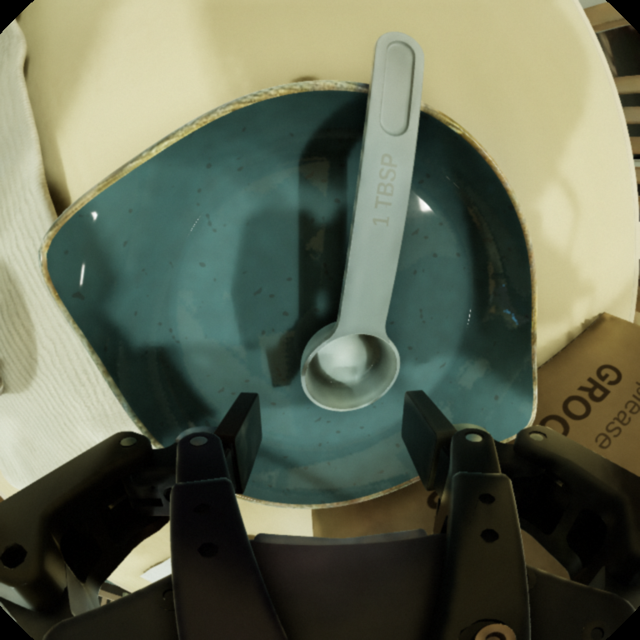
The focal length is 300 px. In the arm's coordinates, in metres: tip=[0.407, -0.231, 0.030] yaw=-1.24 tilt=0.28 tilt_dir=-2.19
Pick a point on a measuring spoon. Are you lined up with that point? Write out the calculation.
Measuring spoon: at (356, 377)
Going straight down, the gripper lands at: (323, 386)
Error right in the picture ≈ 0.016 m
Error up in the picture ≈ 0.002 m
Picture right, in the arm's axes = (cos(yaw), sin(yaw)) = (cos(-1.24), sin(-1.24)) = (0.325, -0.946)
Picture up, in the arm's axes = (-sin(yaw), cos(yaw)) = (0.946, 0.325)
Move = error right × picture right + error up × picture up = 0.016 × (0.325, -0.946) + 0.002 × (0.946, 0.325) = (0.007, -0.014) m
Target = tip + move = (0.407, -0.231) + (0.007, -0.014) = (0.414, -0.245) m
Length of the move = √(0.007² + (-0.014)²) = 0.016 m
Lined up (within 0.02 m)? 0.016 < 0.02, so yes
